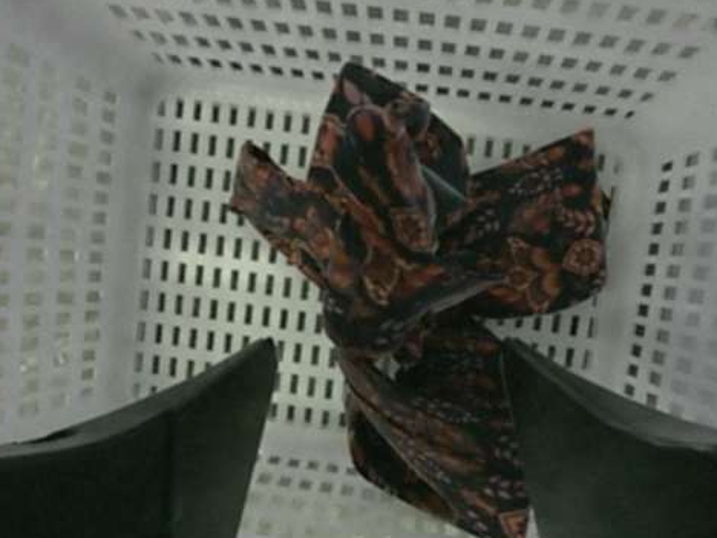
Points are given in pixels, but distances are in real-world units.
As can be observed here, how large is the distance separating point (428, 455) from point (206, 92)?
0.220m

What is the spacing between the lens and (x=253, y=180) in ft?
0.584

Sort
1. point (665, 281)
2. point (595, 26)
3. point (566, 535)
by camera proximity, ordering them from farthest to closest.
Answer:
point (665, 281) → point (595, 26) → point (566, 535)

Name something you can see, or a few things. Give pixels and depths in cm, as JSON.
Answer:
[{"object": "dark patterned cloth", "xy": [445, 457], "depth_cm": 15.6}]

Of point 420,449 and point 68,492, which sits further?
point 420,449

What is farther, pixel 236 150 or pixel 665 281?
pixel 236 150

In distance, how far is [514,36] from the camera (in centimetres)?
17.1

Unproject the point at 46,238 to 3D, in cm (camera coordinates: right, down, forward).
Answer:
(-14.4, -1.3, 21.9)

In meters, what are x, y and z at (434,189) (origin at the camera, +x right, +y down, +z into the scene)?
(0.028, -0.027, 0.145)

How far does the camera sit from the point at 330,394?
0.809ft

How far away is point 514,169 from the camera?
18.3cm

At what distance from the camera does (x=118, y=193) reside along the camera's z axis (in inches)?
9.73

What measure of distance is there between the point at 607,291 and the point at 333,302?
0.554 ft

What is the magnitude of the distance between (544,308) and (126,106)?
0.784 feet

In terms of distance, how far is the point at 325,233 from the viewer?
0.157 m

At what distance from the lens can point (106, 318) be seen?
0.815ft

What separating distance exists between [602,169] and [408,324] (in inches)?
6.44

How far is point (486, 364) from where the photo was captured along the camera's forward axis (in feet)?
0.511
